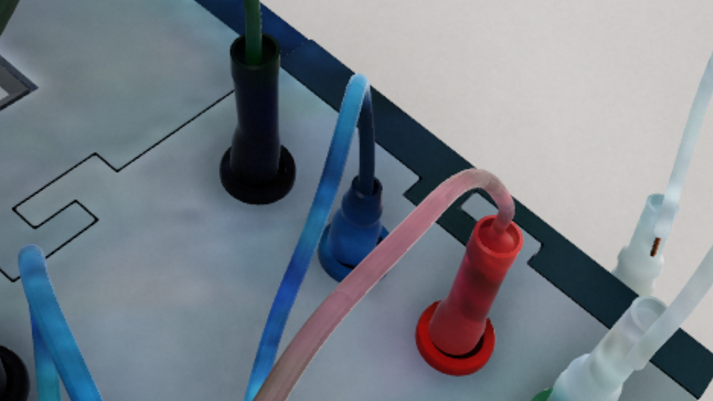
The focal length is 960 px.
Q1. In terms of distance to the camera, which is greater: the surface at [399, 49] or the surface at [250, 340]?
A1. the surface at [399, 49]

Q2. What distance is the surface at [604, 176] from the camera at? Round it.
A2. 11 inches

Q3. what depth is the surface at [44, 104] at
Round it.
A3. 7 inches

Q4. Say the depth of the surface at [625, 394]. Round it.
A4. 6 inches

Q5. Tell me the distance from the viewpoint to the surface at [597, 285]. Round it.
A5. 7 inches

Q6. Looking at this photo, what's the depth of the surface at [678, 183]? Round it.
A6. 6 inches

